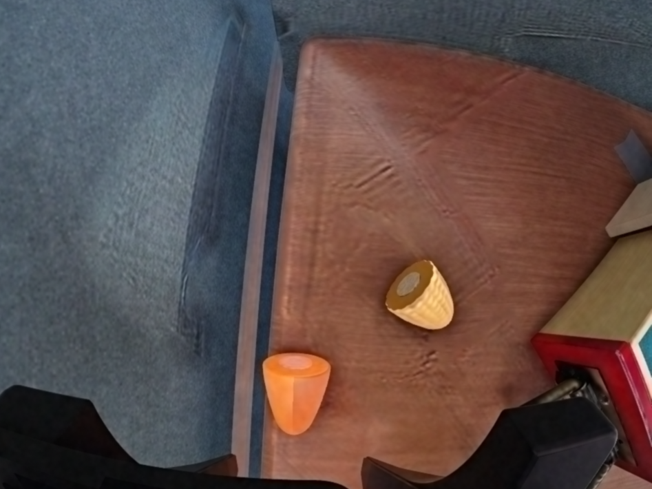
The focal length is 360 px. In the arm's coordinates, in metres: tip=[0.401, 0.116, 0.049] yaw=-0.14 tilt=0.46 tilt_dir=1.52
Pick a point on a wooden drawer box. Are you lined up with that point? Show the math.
Wooden drawer box: at (633, 209)
Where the gripper would land: (304, 431)
Gap right in the picture ≈ 0.235 m
Gap up in the picture ≈ 0.135 m
Picture right, in the arm's axes = (cos(yaw), sin(yaw)) = (cos(-0.14), sin(-0.14)) = (0.990, -0.140)
Picture up, in the arm's axes = (-sin(yaw), cos(yaw)) = (0.140, 0.990)
Move = gap right · picture right + gap up · picture up = 0.235 · (0.990, -0.140) + 0.135 · (0.140, 0.990) = (0.252, 0.101) m
New position = tip + move = (0.401, 0.116) + (0.252, 0.101) = (0.653, 0.217) m
Length of the move = √(0.252² + 0.101²) = 0.271 m
Lined up (within 0.02 m)? 0.271 ≥ 0.02, so no
